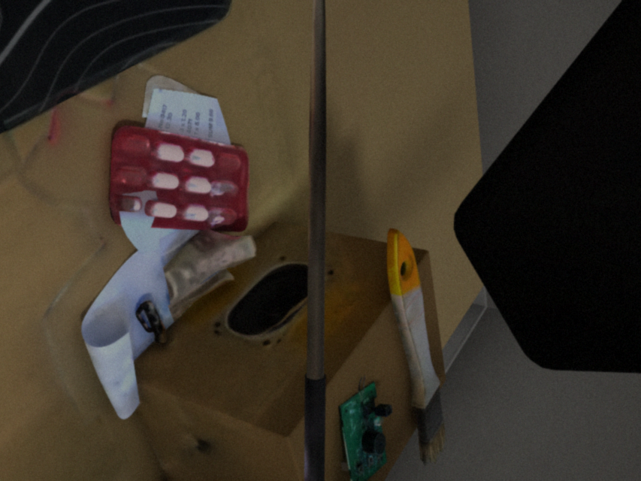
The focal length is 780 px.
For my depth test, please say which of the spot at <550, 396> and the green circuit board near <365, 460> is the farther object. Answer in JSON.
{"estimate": "spot at <550, 396>"}
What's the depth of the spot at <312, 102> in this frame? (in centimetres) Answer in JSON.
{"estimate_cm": 8.3}
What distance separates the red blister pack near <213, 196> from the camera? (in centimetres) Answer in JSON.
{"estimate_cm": 45.2}
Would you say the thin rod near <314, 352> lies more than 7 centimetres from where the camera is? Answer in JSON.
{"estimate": true}
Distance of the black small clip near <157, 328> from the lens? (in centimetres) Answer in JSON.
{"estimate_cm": 42.5}
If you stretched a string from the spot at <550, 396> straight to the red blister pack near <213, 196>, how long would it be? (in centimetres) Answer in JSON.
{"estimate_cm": 114.5}
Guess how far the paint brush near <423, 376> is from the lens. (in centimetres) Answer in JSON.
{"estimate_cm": 45.7}
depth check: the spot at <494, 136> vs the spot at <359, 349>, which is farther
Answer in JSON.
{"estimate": "spot at <494, 136>"}
